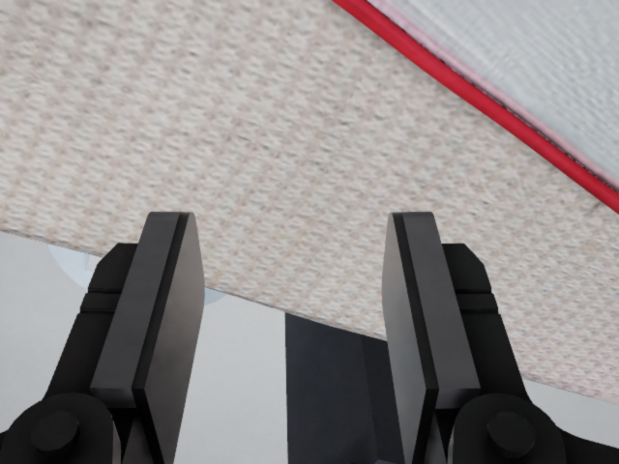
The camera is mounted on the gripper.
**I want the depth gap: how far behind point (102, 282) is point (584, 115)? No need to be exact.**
~7 inches.

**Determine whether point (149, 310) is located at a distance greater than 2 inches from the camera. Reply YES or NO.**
YES.

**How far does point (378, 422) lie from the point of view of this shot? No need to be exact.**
~18 inches.

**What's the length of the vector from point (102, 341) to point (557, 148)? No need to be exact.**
~9 inches.

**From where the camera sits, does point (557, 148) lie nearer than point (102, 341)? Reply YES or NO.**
NO.

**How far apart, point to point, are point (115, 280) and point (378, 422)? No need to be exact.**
~15 inches.

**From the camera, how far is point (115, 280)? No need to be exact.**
~4 inches.

